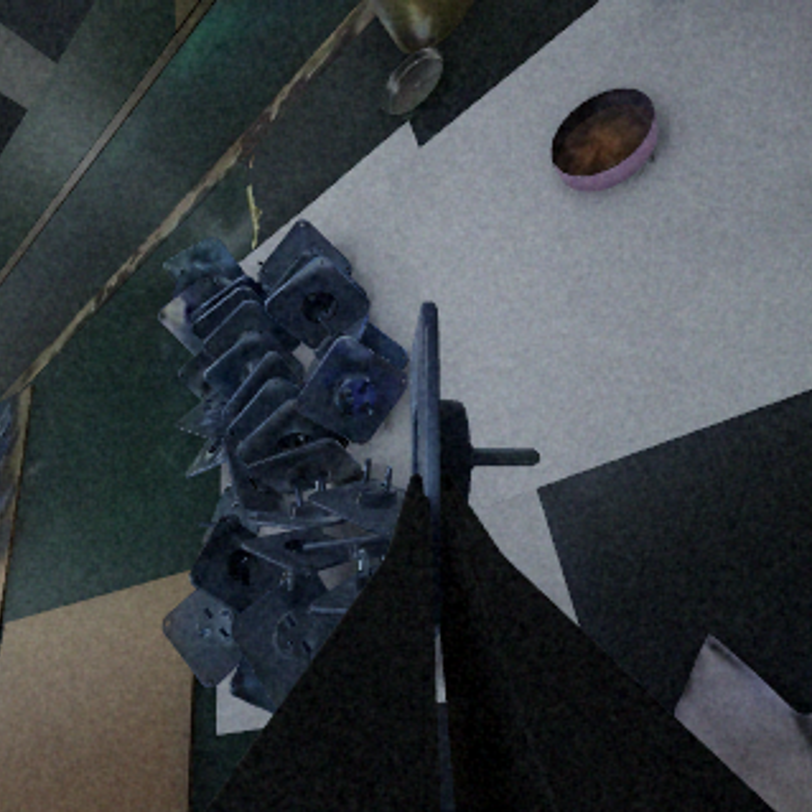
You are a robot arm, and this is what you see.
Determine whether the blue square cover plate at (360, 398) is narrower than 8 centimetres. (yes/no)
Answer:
Yes.
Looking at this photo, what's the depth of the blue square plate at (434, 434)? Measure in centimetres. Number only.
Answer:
8.8
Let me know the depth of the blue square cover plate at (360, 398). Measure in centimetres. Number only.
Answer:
33.3
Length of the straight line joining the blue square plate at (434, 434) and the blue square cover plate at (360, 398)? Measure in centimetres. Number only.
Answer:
24.7
